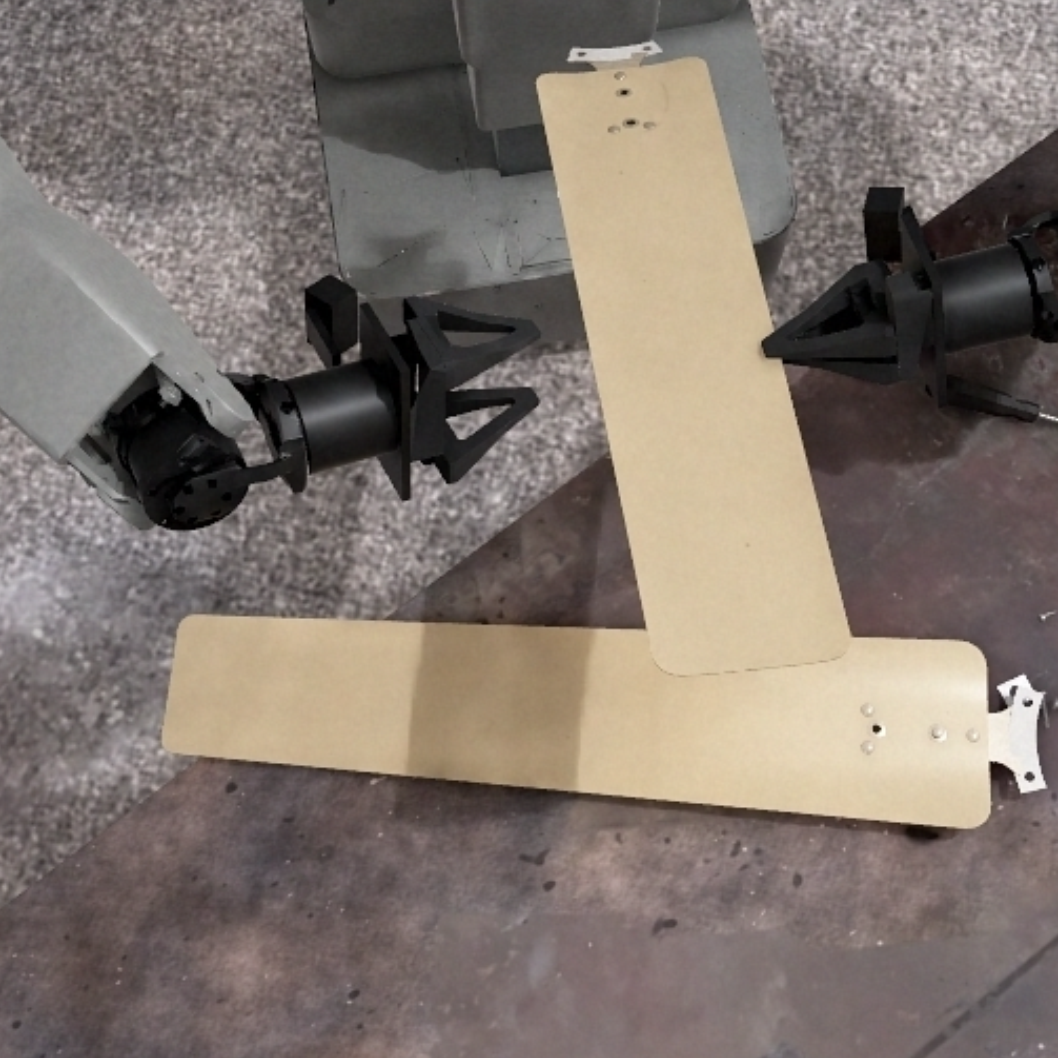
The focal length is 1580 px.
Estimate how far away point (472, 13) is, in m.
1.40
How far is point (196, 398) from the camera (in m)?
0.87
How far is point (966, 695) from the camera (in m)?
1.09
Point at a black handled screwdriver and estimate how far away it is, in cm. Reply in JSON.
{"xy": [987, 398], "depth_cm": 116.2}
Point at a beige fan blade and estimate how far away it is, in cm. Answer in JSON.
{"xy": [655, 202], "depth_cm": 108.6}
